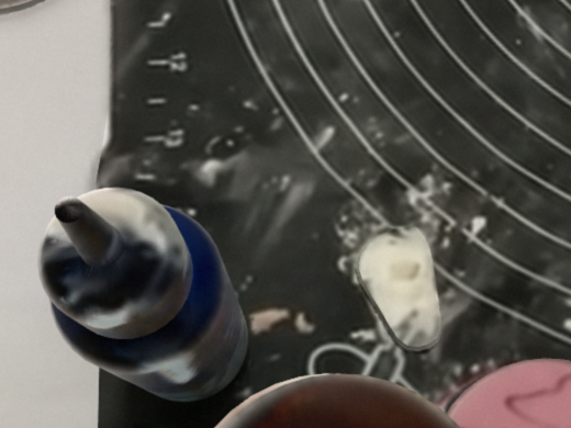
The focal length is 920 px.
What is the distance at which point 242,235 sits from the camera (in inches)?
10.12

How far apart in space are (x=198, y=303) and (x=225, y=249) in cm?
9.3

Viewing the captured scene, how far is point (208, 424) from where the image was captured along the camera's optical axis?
0.242 meters

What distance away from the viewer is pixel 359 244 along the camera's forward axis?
25.6cm

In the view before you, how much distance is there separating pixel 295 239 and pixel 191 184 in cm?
3.3

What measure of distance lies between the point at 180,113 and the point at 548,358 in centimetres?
12.4

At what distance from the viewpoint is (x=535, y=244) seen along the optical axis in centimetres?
25.5

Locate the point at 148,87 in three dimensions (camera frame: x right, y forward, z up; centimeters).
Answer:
(-4.0, 27.1, 3.7)

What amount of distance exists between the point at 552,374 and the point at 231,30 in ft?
0.442

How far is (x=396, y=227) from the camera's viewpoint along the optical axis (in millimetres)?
254

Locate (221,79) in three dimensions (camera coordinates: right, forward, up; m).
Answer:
(-0.019, 0.271, 0.039)

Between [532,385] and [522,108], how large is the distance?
0.270 ft

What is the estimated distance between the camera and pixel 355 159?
0.862 feet

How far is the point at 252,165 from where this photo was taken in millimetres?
263

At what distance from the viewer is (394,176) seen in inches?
10.28

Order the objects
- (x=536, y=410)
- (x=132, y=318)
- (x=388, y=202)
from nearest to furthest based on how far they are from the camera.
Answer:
(x=132, y=318) → (x=536, y=410) → (x=388, y=202)

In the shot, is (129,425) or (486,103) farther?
(486,103)

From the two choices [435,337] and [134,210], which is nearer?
[134,210]

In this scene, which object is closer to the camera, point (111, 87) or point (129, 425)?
point (129, 425)

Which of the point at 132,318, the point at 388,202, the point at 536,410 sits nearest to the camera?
the point at 132,318

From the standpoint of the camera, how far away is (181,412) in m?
0.243

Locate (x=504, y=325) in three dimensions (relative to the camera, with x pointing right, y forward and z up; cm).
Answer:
(5.9, 24.8, -3.0)
